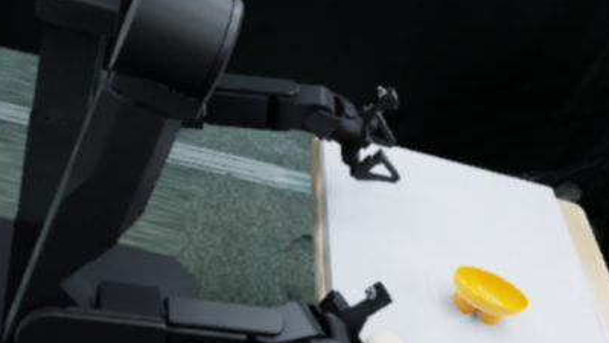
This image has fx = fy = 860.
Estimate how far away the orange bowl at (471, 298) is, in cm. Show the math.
Real size ≈ 11.7 cm
Opposite edges: (453, 281), (520, 313)
Apparent size = √((520 − 453)² + (313 − 281)²) = 74 px
Depth = focal length × real size ÷ apparent size = 860 × 11.7 ÷ 74 = 136.0 cm
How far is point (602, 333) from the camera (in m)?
1.490
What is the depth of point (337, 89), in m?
2.610
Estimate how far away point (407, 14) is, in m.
2.422
